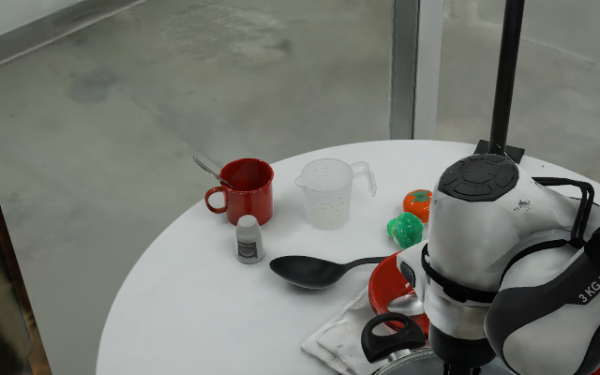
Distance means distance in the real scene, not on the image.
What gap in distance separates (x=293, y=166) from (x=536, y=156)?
1.34 meters

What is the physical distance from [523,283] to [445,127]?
2153 millimetres

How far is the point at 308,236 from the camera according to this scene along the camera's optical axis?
5.038ft

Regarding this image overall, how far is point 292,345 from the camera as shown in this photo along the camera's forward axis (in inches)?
53.87

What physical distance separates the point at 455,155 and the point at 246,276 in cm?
44.5

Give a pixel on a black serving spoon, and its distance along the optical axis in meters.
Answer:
(305,266), 1.469 meters

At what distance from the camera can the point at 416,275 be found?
980mm

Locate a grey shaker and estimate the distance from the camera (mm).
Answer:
(248, 247), 1472 mm

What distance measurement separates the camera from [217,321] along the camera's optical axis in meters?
1.41

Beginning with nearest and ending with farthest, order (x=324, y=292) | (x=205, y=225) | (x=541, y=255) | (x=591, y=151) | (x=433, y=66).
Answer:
(x=541, y=255), (x=324, y=292), (x=205, y=225), (x=433, y=66), (x=591, y=151)

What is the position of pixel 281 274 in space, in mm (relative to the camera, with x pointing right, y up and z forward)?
(-27, -127, 1439)

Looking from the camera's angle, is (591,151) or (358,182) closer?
(358,182)

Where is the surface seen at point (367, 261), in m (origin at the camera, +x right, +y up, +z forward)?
(0.099, -0.109, 1.445)

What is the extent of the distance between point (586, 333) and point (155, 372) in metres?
0.72

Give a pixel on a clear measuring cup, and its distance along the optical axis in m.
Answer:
[332,196], 1.491 m

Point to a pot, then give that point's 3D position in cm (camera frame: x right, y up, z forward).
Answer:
(399, 341), at (12.5, -19.3, 122.8)

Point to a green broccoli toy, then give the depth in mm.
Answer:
(409, 235), 1483 mm

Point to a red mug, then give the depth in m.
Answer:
[247,201], 1.514 m

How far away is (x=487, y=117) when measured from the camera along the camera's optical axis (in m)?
2.97

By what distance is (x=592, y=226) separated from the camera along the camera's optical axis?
0.85 metres

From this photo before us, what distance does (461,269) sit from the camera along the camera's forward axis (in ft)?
2.93

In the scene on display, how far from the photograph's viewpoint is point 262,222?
155.3 centimetres

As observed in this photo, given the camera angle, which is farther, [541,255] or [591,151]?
[591,151]
